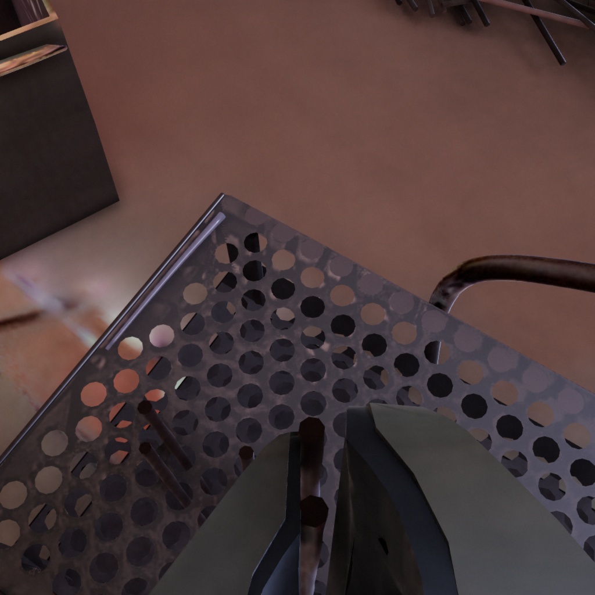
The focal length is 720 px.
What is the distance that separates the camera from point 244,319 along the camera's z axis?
0.233m

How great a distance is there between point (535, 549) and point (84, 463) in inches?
8.56

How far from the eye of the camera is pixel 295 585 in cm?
9.2

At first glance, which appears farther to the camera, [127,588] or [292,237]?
[127,588]

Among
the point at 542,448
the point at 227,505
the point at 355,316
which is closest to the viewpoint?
the point at 227,505

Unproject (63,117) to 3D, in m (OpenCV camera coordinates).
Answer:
(-0.096, -0.074, 0.296)

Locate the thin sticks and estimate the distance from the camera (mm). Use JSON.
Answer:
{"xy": [528, 9], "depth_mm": 376}

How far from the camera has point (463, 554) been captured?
0.061 meters

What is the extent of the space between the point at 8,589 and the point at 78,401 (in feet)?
0.181

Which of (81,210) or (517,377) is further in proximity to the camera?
(81,210)

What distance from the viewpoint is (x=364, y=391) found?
222 mm

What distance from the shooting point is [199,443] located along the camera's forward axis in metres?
0.215

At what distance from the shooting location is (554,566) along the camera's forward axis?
6.1cm

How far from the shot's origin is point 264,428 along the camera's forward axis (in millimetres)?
217

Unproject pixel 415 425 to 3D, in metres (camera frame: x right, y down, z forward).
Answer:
(0.012, 0.013, 0.073)

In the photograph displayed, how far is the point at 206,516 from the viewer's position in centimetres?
28.0

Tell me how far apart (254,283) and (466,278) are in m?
0.069
